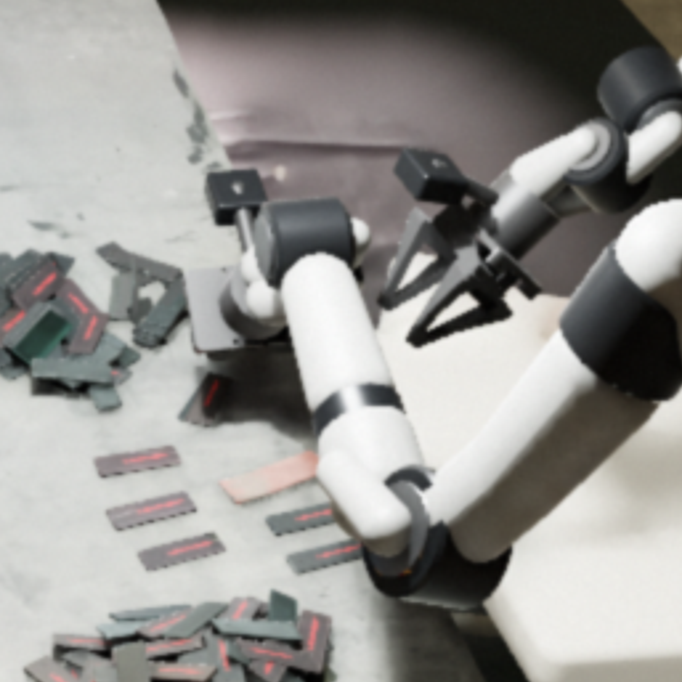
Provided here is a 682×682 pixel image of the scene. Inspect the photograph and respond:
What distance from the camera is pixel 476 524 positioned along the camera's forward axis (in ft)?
5.85

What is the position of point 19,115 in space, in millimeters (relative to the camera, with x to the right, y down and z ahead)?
(-289, -203, 2544)

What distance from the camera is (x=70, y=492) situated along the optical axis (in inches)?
84.02

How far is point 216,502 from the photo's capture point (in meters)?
2.14

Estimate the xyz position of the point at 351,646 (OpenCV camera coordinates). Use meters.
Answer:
(0.008, 0.220, 2.026)

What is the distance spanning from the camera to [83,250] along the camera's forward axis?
2386 millimetres

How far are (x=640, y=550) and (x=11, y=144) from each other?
670 millimetres

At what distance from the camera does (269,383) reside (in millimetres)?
2264

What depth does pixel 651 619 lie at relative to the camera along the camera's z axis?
2240mm

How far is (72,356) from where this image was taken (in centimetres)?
224.1

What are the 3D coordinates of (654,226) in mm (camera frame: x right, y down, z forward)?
(188, -68, 1680)

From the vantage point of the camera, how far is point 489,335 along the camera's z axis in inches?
99.44

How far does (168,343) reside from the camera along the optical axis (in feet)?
7.53
